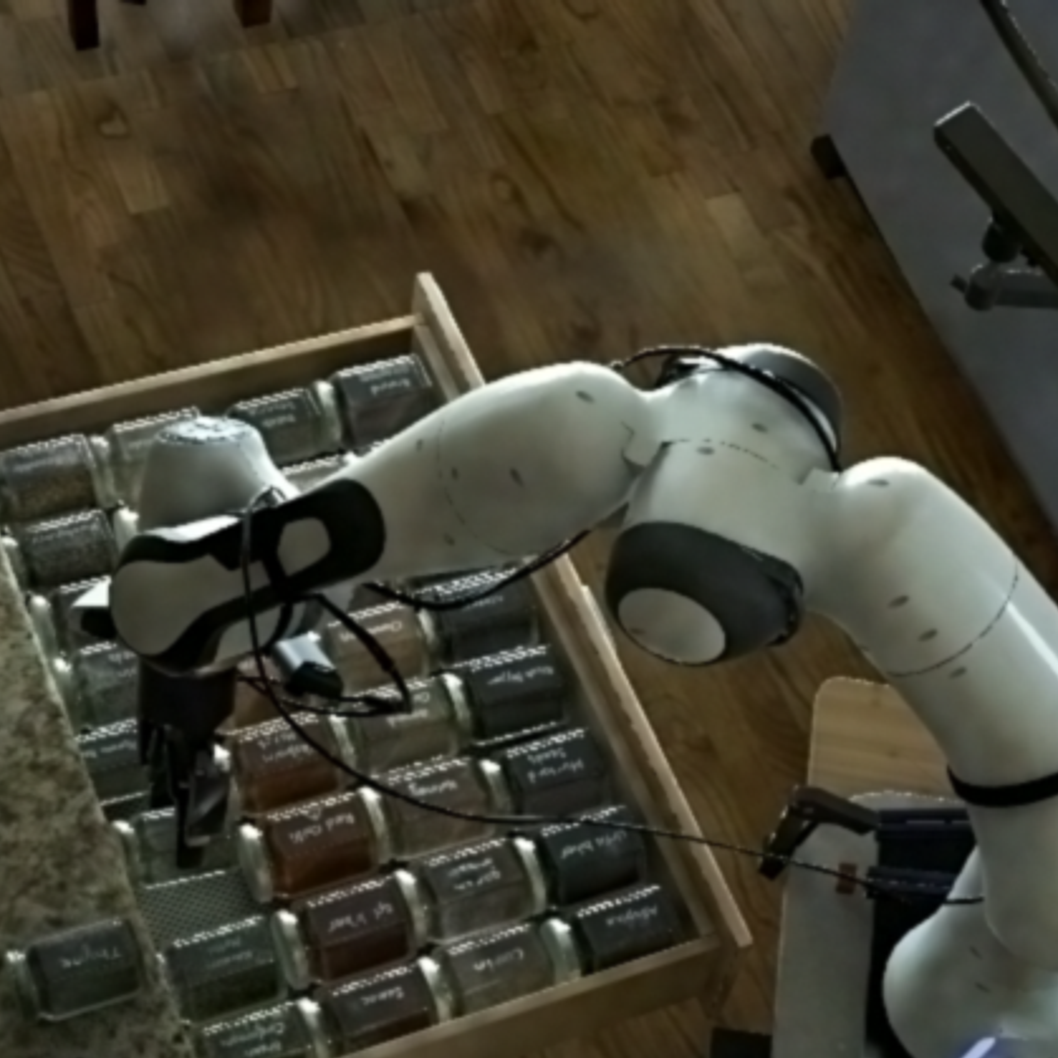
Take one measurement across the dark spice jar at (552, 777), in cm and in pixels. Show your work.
Actual size ≈ 8.7 cm
Edges: (505, 792), (605, 762)
Apparent size = sqrt((605 - 505)^2 + (792 - 762)^2) = 104 px
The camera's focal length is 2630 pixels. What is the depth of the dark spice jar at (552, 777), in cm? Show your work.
Distance from the camera = focal length * actual size / apparent size = 2630 * 8.7 / 104 = 220.0 cm
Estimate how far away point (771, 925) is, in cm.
305.1
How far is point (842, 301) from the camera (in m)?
3.54
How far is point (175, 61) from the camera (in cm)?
357.3
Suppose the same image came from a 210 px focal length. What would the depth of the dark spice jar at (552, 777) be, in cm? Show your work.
Distance from the camera = focal length * actual size / apparent size = 210 * 8.7 / 104 = 17.6 cm
